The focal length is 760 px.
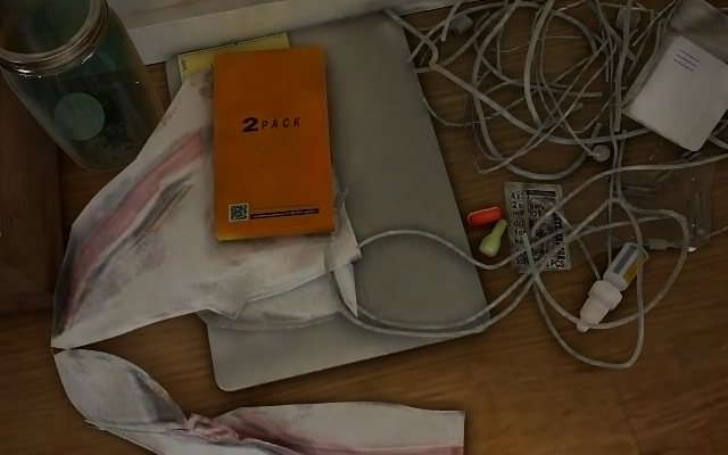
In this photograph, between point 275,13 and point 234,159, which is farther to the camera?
point 275,13

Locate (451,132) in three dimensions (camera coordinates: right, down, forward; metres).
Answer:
(0.076, -0.083, 0.661)

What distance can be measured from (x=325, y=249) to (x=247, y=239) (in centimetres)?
6.5

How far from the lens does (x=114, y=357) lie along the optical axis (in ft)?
1.851

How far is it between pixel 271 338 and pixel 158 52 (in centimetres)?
28.5

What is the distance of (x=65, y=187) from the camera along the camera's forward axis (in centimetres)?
65.1

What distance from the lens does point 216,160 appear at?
2.025 feet

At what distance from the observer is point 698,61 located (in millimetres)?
610

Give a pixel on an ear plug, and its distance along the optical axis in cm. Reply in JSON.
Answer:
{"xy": [471, 217], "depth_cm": 62.1}

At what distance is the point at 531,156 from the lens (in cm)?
65.1

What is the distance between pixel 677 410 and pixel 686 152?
21.8cm

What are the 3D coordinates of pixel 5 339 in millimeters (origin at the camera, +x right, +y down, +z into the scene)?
(-286, 89, 603)

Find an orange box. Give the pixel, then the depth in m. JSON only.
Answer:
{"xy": [279, 98], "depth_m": 0.638}

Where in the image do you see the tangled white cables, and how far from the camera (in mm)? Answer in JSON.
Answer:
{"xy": [628, 13], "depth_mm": 615}

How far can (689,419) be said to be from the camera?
567mm

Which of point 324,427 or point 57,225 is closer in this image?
point 324,427

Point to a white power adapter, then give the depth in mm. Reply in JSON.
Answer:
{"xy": [663, 102], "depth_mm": 617}

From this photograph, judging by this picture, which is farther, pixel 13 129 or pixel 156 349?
pixel 156 349

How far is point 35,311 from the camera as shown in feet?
2.003

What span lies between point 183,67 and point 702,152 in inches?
18.05

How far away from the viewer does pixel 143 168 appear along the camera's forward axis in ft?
2.021
